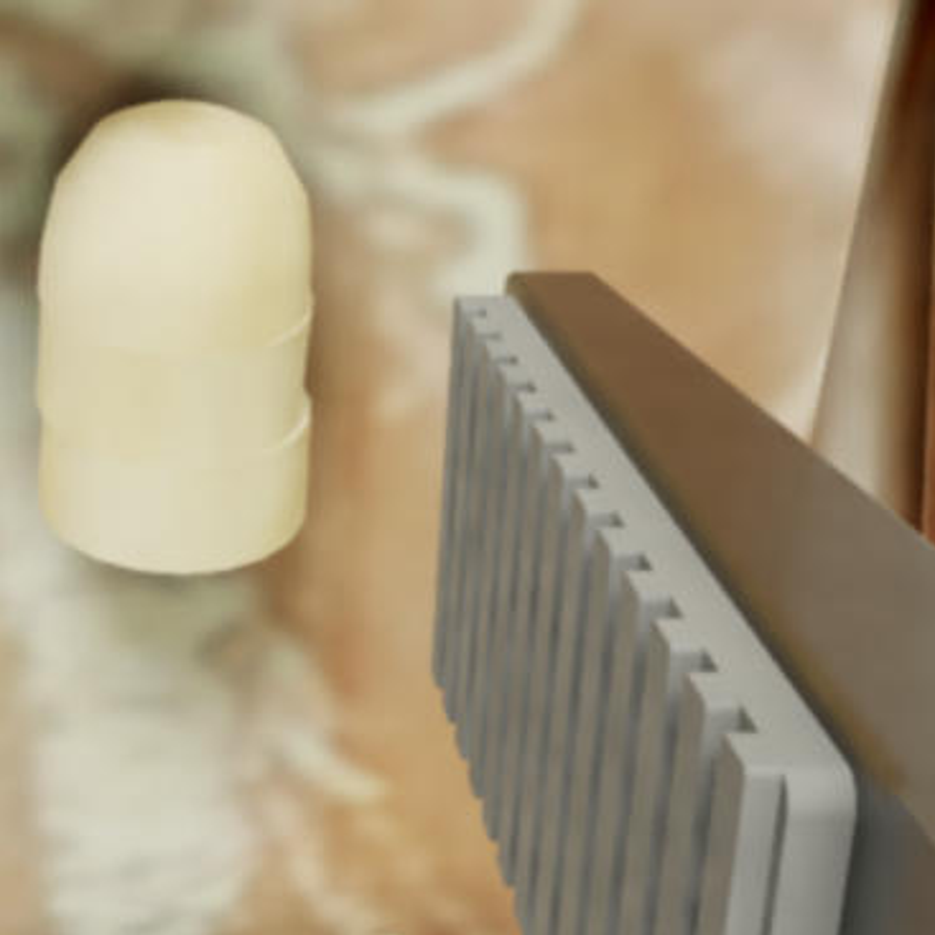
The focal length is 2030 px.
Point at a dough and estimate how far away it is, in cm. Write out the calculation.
Position in the image: (202, 518)
Edges: (41, 506), (308, 475)
Size in the image = √((308 − 41)² + (506 − 475)²) = 269 px
Actual size ≈ 2.5 cm
Distance from the camera = focal length × actual size / size in the image = 2030 × 2.5 / 269 = 18.9 cm
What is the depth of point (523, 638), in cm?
8.9
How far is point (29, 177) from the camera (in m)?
0.189
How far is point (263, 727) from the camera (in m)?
0.229
